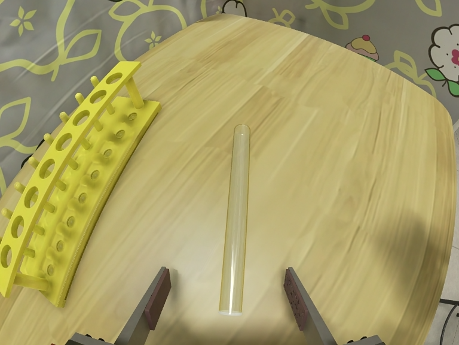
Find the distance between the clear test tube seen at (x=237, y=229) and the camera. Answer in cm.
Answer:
It's roughly 19.1 centimetres from the lens.
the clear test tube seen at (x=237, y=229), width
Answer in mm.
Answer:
I'd put it at 19 millimetres.
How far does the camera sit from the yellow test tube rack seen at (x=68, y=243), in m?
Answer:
That's 0.193 metres.
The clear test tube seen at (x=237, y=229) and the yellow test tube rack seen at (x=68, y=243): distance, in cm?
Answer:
Best guess: 18.5 centimetres.
